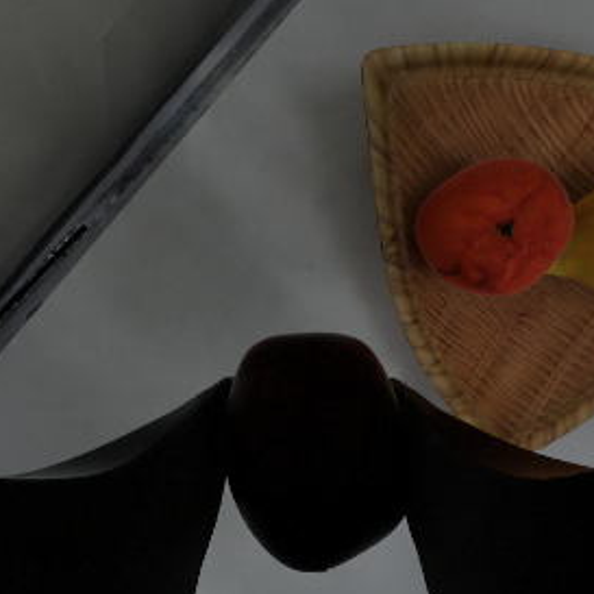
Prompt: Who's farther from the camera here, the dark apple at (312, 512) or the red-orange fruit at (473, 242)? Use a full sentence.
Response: Seen from the camera, of the dark apple at (312, 512) and the red-orange fruit at (473, 242) the further one is the red-orange fruit.

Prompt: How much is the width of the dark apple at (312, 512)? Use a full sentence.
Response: Measured across, the dark apple at (312, 512) comes to 2.1 inches.

